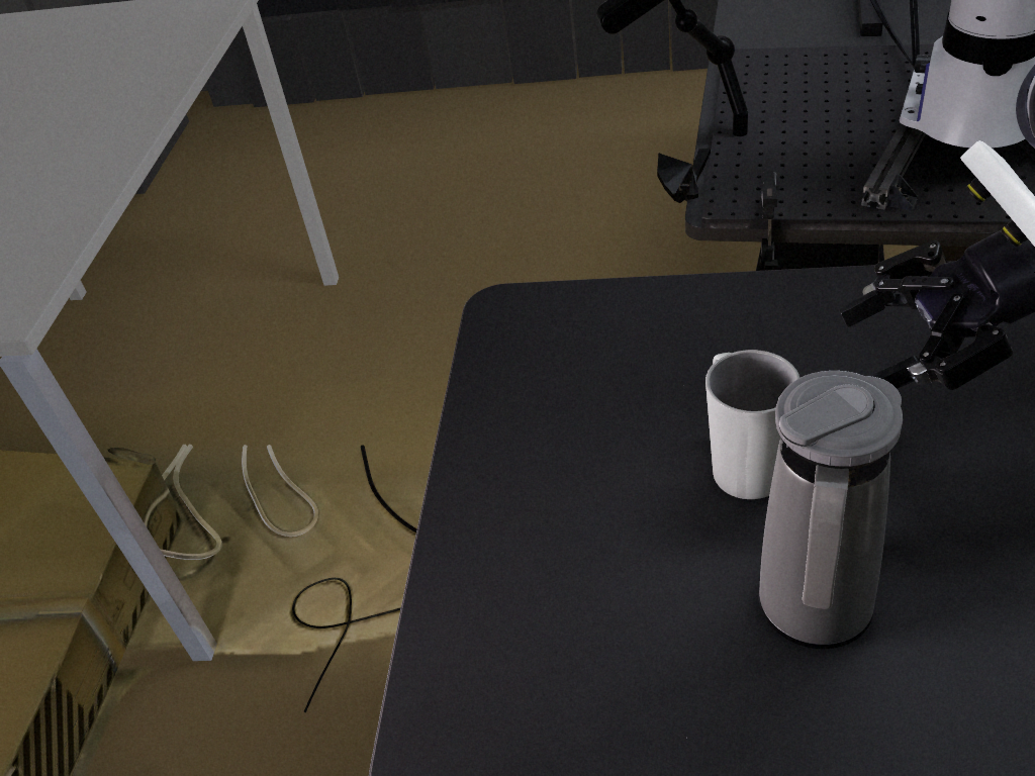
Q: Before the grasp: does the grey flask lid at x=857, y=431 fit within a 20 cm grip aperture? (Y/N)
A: Y
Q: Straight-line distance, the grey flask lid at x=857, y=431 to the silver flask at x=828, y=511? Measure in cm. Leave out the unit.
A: 5.9
